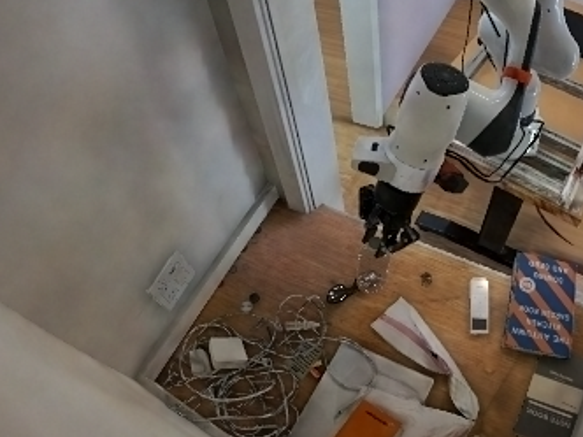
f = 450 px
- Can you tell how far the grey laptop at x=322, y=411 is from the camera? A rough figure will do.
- Around 0.87 meters.
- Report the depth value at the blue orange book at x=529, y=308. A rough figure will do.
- Around 0.87 meters.
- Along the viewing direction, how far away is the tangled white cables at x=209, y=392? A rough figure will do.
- Around 0.93 meters.
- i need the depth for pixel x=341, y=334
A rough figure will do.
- Around 0.97 meters.
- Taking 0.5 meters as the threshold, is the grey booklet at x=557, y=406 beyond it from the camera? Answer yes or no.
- Yes.
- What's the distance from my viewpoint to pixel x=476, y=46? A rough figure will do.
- Around 1.45 meters.
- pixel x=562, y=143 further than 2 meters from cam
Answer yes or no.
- No.
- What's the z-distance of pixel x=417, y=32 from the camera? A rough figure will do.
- Around 2.30 meters.
